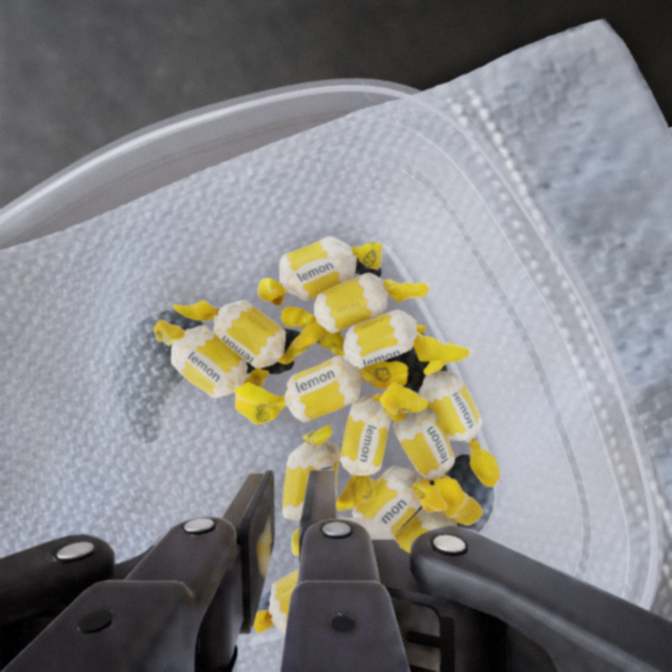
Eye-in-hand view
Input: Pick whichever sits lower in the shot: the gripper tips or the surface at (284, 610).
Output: The surface at (284, 610).
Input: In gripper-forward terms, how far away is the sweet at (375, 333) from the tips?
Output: Approximately 2.1 centimeters.
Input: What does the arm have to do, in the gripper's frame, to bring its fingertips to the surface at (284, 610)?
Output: Left 0.5 centimeters / down 4.2 centimeters / forward 2.1 centimeters.
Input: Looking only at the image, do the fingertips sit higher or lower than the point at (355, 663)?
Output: Higher.
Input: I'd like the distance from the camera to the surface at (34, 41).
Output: Approximately 16.6 centimeters.
